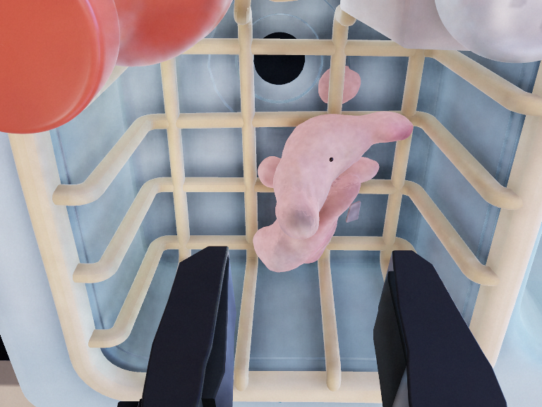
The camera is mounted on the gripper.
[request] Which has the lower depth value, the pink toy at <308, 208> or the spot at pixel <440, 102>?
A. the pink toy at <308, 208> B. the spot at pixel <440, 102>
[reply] A
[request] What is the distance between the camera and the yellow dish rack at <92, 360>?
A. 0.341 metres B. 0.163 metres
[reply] B
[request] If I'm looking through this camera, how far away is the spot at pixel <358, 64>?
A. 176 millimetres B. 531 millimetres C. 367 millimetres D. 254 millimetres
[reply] A
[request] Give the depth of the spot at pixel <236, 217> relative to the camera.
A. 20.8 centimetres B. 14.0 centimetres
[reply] A
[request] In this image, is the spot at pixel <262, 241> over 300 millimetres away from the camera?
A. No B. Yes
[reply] A
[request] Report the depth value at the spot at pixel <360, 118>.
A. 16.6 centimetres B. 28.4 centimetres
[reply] A
